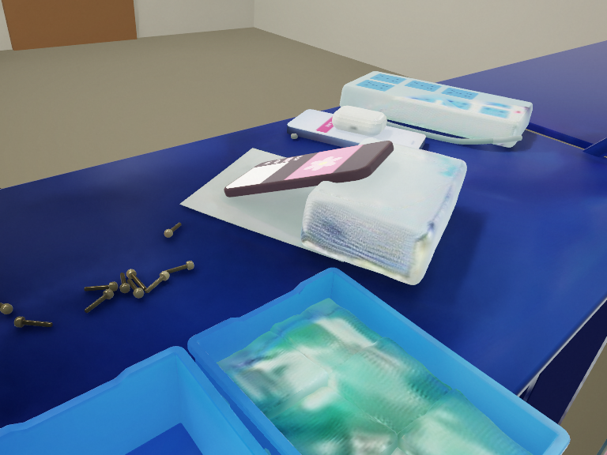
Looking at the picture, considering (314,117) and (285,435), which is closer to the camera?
(285,435)

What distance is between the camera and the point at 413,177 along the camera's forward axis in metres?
0.39

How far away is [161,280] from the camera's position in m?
0.33

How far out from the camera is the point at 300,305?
26.6 cm

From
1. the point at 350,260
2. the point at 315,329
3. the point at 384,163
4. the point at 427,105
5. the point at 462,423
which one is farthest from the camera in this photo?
the point at 427,105

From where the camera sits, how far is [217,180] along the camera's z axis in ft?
1.47

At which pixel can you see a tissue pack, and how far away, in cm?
[390,211], 34.0 cm

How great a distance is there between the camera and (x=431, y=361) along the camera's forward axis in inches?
9.33

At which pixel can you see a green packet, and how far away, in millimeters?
(326, 339), 249 millimeters

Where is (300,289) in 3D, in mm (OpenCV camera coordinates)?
(-1, 33, 262)

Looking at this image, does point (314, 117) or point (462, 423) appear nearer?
point (462, 423)

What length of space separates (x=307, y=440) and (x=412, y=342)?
0.07 meters

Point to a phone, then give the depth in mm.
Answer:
(352,165), 365 mm

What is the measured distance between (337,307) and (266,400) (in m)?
0.07

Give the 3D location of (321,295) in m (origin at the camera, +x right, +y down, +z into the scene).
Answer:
(0.010, 0.038, 0.276)

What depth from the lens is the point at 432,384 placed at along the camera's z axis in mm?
231

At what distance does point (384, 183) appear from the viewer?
0.37 m

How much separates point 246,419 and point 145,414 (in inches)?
1.94

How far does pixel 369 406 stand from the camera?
0.22m

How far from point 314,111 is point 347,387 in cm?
43.7

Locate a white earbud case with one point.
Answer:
[356,124]
